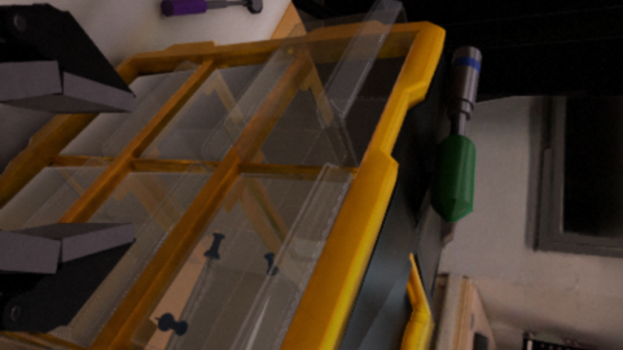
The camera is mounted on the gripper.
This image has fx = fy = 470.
[INFO] Vertical gripper aim correction toward the driver (wrist cam): up
[INFO] pre-approach gripper alignment for the socket: 0.153 m right and 0.066 m up
[INFO] gripper-frame up/down to the point at 115,344: 0.080 m down
[INFO] fingertips → the point at 342,262: 0.104 m
[INFO] the socket depth from viewpoint: 0.324 m
[INFO] the point at 13,180 gripper-relative location: 0.175 m left, 0.009 m down and 0.181 m forward
